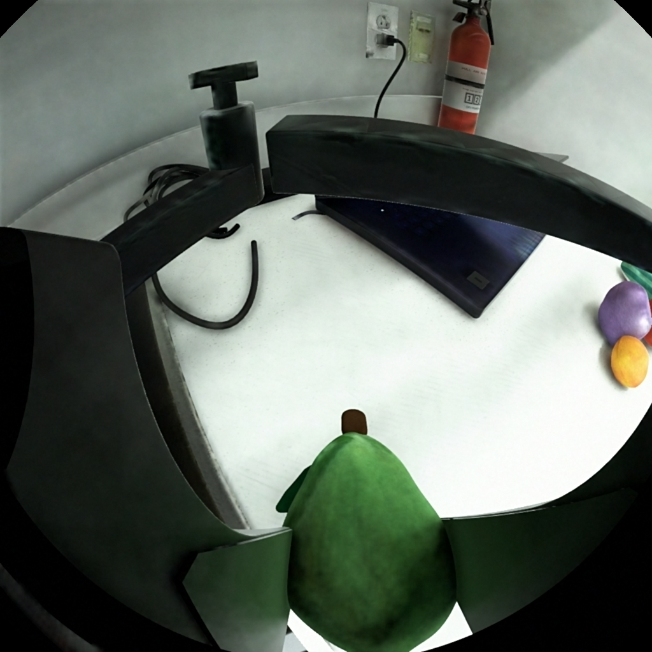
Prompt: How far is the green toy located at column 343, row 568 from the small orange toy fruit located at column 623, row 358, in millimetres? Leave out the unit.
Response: 304

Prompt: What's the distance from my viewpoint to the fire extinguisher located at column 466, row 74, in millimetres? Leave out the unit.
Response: 388

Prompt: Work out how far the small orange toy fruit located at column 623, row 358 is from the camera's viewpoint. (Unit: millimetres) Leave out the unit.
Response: 182

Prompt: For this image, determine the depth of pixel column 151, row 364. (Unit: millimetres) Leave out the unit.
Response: 218

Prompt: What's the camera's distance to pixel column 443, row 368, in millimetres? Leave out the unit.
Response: 220

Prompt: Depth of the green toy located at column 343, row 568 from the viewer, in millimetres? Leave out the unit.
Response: 60

